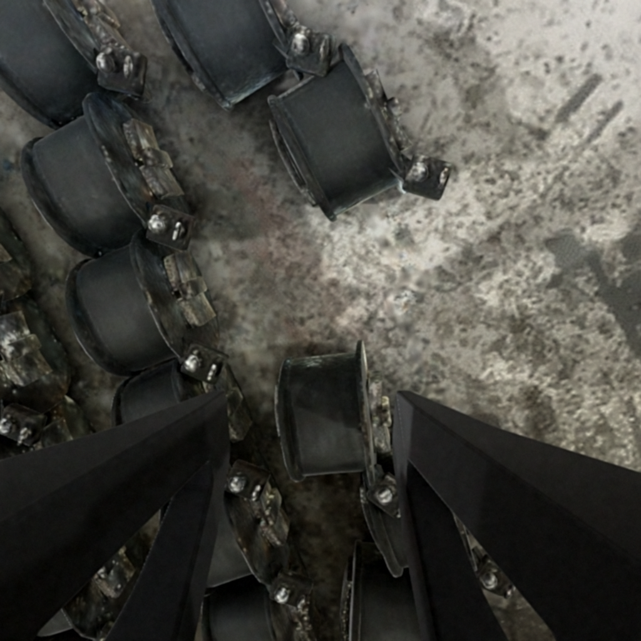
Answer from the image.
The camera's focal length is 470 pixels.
the spot at pixel 202,568 further from lens than the spot at pixel 285,378
No.
What's the camera's distance to the spot at pixel 61,28? Give it in centimetres. Digits only.
9.2
what is distance of the spot at pixel 213,572 to the camera
Give it in centimetres. Digits only.
11.5
please estimate depth for the spot at pixel 447,544
Give it in centimetres. Digits only.
7.1
How far off is the spot at pixel 439,603 from whoever took this picture? Give it in centimetres. Digits only.
6.6
